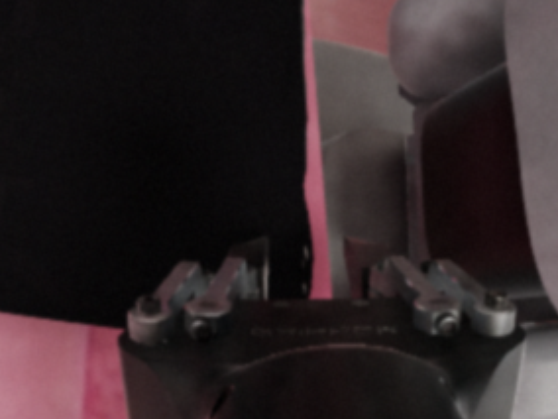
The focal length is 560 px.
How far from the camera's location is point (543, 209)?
186mm

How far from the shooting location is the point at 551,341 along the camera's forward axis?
9.40 inches

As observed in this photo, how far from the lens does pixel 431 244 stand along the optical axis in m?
0.290

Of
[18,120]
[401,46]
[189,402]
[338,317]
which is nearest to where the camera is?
[189,402]

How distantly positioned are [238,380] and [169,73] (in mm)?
177

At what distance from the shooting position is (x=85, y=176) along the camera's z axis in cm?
21.9

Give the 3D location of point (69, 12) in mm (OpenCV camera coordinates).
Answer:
(-94, -85, 226)

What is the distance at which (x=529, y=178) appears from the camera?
7.59 inches

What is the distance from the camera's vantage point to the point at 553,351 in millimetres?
235

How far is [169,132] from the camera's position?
0.778 ft

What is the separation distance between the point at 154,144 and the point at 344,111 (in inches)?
16.34

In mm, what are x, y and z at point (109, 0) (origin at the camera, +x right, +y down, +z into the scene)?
(-79, -93, 235)

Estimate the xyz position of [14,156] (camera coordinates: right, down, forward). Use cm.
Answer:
(-10.6, -1.8, 20.8)

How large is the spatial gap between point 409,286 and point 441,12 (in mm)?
210

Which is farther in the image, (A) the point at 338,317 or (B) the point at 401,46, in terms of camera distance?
(B) the point at 401,46

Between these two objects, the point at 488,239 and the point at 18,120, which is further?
the point at 488,239

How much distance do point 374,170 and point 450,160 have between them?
0.824ft

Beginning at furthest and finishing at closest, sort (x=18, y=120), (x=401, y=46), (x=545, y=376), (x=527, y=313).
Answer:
(x=401, y=46) → (x=527, y=313) → (x=545, y=376) → (x=18, y=120)

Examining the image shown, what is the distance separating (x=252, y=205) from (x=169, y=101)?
2.30 inches

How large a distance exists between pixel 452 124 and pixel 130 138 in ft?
0.530

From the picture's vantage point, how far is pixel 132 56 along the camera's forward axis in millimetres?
236

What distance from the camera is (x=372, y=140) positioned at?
0.534 metres

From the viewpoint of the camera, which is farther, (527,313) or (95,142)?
(527,313)
